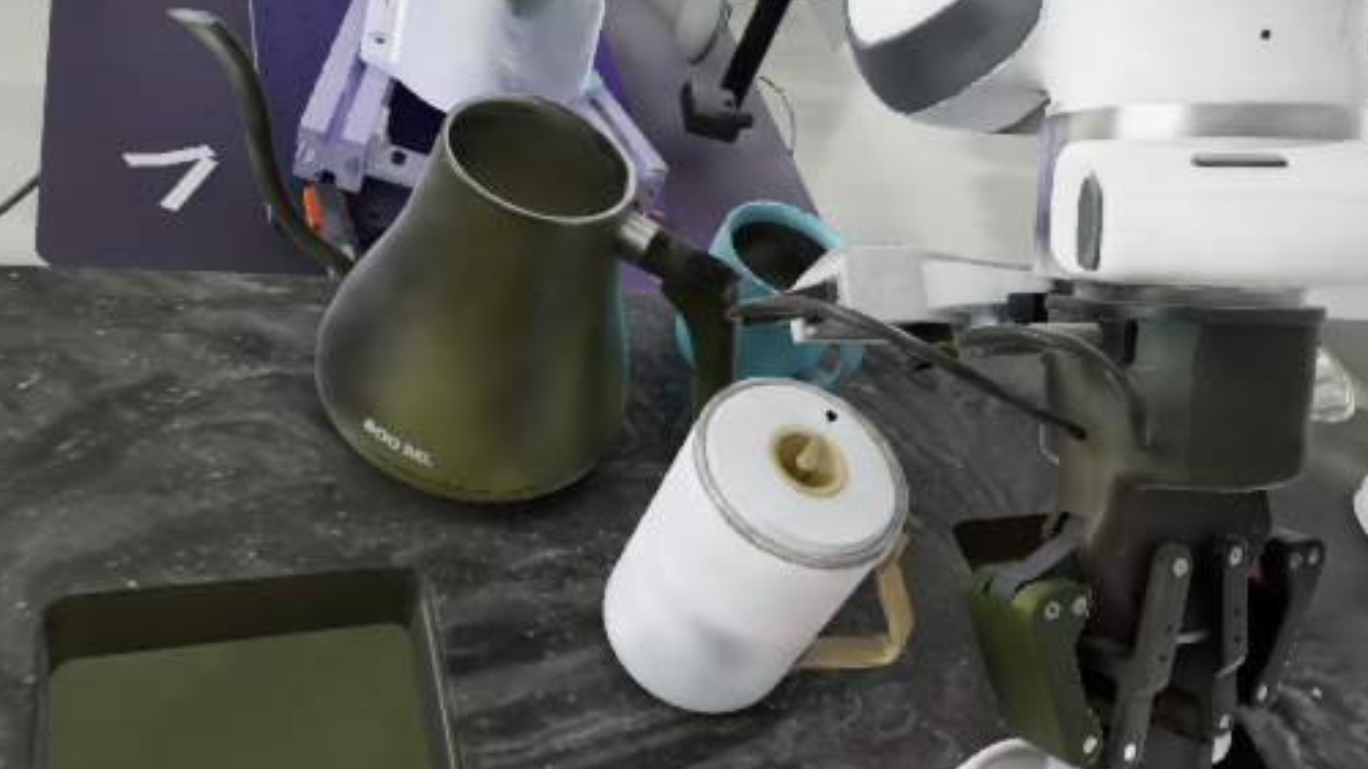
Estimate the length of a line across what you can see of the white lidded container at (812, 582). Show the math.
Physical span ≈ 12.1 cm
Edges: (656, 495), (908, 636)
Span in the image = sqrt((908 - 656)^2 + (636 - 495)^2) = 289 px
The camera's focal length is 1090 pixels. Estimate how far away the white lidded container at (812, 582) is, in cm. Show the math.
Distance = focal length * physical span / span in the image = 1090 * 12.1 / 289 = 45.6 cm
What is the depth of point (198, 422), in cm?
49.0
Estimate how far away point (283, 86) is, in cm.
81.5
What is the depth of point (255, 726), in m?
0.801
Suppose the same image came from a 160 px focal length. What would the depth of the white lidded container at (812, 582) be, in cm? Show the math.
Distance = focal length * physical span / span in the image = 160 * 12.1 / 289 = 6.7 cm
